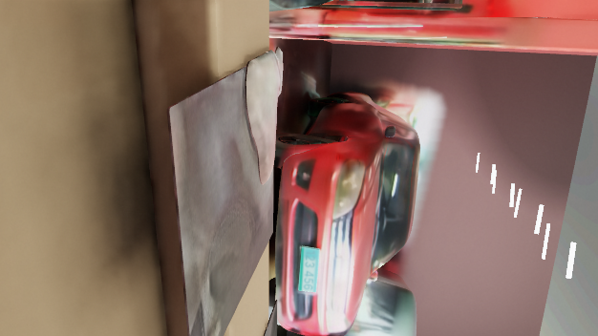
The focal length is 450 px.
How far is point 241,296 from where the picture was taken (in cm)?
20.9

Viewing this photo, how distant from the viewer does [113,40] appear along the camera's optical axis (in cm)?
14.4

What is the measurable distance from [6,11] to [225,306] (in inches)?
5.19

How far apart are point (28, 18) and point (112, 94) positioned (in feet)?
0.131

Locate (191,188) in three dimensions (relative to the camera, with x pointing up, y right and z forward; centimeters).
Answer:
(-0.6, -3.4, 13.9)

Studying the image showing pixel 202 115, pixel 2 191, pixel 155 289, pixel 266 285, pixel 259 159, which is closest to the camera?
pixel 2 191

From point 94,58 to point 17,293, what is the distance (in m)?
0.070

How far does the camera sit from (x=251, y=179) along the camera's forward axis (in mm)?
209

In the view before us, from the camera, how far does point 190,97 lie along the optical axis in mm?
132

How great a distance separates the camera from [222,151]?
0.164 metres

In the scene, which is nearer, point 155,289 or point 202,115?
point 202,115

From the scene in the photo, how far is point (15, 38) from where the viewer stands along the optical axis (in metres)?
0.106

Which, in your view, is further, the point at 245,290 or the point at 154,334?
the point at 245,290

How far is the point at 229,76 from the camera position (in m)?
0.165

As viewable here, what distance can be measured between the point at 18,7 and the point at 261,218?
15.2cm

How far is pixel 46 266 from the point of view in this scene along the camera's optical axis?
123mm

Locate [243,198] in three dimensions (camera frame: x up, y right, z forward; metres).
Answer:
(-0.013, -0.025, 0.197)
